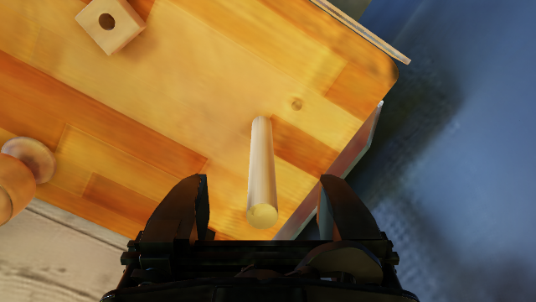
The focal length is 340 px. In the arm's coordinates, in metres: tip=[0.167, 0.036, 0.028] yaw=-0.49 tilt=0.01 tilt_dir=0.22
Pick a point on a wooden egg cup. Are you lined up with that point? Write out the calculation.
Wooden egg cup: pixel (34, 164)
Where the gripper would land: (264, 120)
Offset right in the picture ≈ -0.176 m
Offset up in the picture ≈ -0.031 m
Picture right, in the arm's axes = (cos(yaw), sin(yaw)) = (cos(-0.49), sin(-0.49)) = (0.882, -0.471)
Picture up, in the arm's axes = (-sin(yaw), cos(yaw)) = (0.471, 0.882)
Move = offset right * picture right + offset up * picture up = -0.176 * (0.882, -0.471) + (-0.031) * (0.471, 0.882) = (-0.170, 0.056) m
New position = tip + move = (0.167, 0.036) + (-0.170, 0.056) = (-0.003, 0.092) m
Length of the move = sqrt((-0.170)^2 + 0.056^2) = 0.179 m
Lined up (within 0.02 m)? 0.179 >= 0.02, so no
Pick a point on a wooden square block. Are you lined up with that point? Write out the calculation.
Wooden square block: pixel (97, 8)
Where the gripper would land: (264, 120)
Offset right in the picture ≈ -0.104 m
Offset up in the picture ≈ 0.080 m
Picture right, in the arm's axes = (cos(yaw), sin(yaw)) = (cos(-0.49), sin(-0.49)) = (0.882, -0.471)
Picture up, in the arm's axes = (-sin(yaw), cos(yaw)) = (0.471, 0.882)
Move = offset right * picture right + offset up * picture up = -0.104 * (0.882, -0.471) + 0.080 * (0.471, 0.882) = (-0.054, 0.120) m
New position = tip + move = (0.167, 0.036) + (-0.054, 0.120) = (0.113, 0.156) m
Length of the move = sqrt((-0.054)^2 + 0.120^2) = 0.132 m
Lined up (within 0.02 m)? 0.132 >= 0.02, so no
